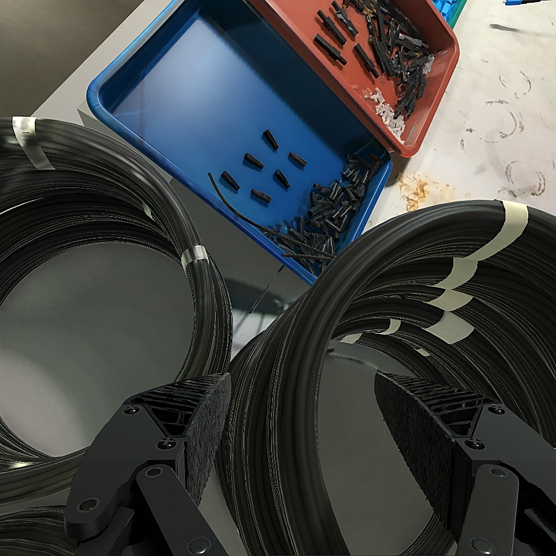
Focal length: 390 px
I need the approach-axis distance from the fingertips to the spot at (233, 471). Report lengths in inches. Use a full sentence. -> Depth-wise, along the approach, the spot at (233, 471) lies in front of the fingers by 1.8 inches.
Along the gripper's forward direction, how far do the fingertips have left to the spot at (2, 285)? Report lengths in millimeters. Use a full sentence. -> Moving straight along its axis, the tool tip reaches the level of the spot at (2, 285) after 222 millimeters.
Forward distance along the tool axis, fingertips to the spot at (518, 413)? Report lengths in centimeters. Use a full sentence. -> The approach depth from the fingertips to the spot at (518, 413) is about 14.6 centimeters.
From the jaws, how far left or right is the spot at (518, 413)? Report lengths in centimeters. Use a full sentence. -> To be in line with the spot at (518, 413), the fingertips should slide 19.5 centimeters right.
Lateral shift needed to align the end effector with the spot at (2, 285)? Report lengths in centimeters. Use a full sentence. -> I need to move sideways to line up with the spot at (2, 285), and the move is 29.1 centimeters left.
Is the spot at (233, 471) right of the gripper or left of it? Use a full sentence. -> To bring the tool in line with the spot at (233, 471), nudge it left.
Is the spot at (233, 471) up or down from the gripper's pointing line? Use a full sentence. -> To aim directly at the spot at (233, 471), the end effector must shift, in its own frame, down.
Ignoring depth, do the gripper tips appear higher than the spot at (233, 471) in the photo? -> Yes.
